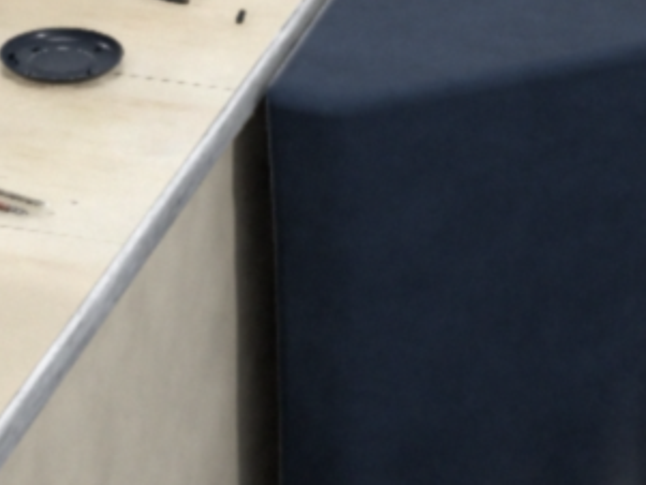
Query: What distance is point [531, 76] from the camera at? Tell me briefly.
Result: Somewhere near 3.50 meters.
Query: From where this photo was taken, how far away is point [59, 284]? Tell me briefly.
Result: Its depth is about 2.99 meters.
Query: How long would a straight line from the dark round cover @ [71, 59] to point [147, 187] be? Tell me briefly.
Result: The distance is about 0.34 meters.
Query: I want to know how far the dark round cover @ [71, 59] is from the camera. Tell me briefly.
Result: About 3.48 meters.
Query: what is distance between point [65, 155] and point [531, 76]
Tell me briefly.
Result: Close to 0.61 meters.
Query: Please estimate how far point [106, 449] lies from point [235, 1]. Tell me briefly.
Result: Best guess: 0.72 meters.
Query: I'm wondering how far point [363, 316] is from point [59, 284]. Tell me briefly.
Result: About 0.66 meters.
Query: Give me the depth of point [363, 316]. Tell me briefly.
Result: I'd estimate 3.56 meters.
